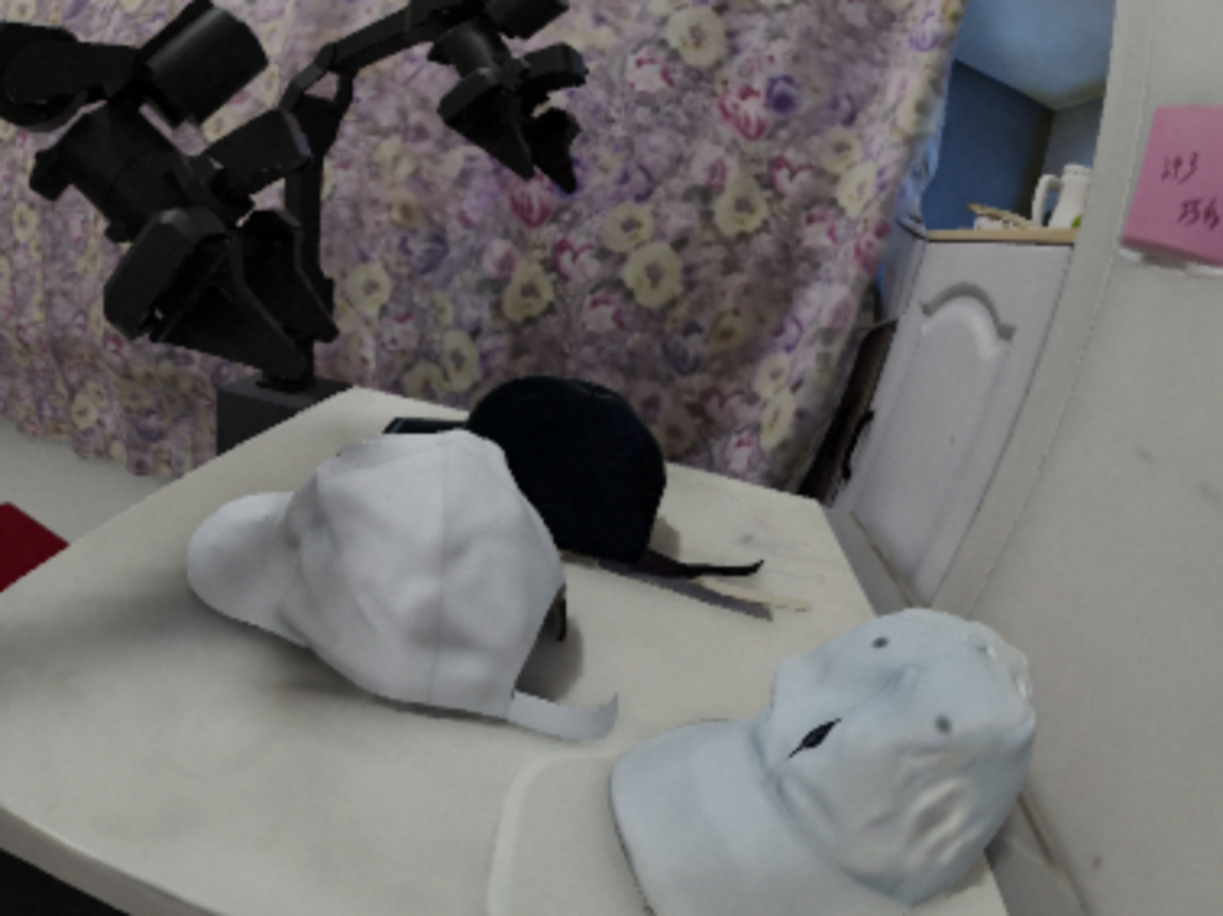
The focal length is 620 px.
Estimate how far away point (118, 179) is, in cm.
22.9
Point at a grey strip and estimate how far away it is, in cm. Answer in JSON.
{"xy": [629, 568], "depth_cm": 51.9}
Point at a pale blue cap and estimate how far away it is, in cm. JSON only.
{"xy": [904, 788], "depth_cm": 24.4}
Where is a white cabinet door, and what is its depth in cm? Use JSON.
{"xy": [949, 399], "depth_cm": 67.2}
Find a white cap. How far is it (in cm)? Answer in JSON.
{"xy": [454, 558], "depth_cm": 31.8}
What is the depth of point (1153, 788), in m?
0.25
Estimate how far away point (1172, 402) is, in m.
0.31
